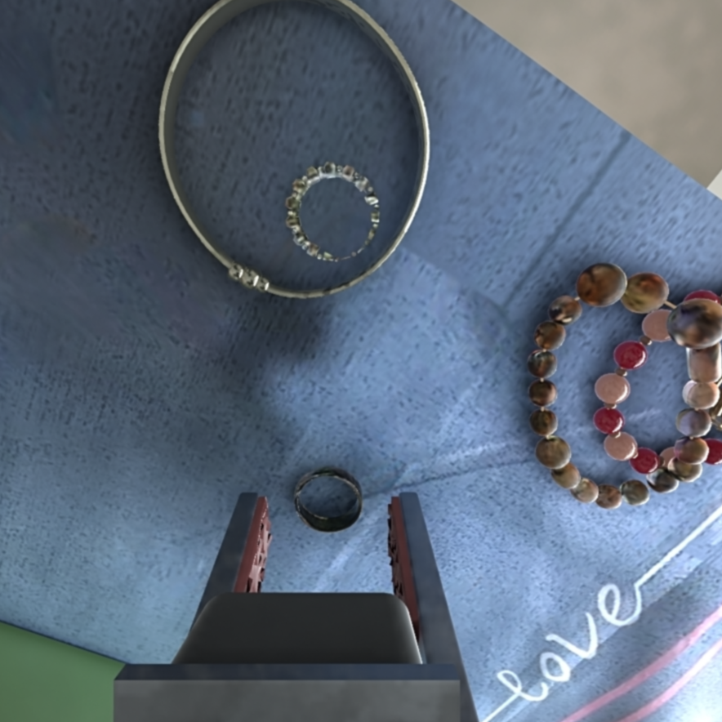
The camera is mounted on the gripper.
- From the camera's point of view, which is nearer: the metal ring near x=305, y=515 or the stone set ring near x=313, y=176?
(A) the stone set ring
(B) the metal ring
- (A) the stone set ring
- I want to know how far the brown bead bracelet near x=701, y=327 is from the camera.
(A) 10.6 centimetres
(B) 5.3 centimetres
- (A) 10.6 centimetres
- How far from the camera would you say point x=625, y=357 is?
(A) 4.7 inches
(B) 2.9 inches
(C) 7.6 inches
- (A) 4.7 inches
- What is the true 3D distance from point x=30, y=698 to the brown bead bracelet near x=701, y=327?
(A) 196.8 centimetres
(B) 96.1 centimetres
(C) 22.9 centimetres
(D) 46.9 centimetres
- (C) 22.9 centimetres
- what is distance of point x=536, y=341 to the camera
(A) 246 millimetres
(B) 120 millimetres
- (B) 120 millimetres
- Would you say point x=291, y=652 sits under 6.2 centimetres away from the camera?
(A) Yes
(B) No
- (A) Yes
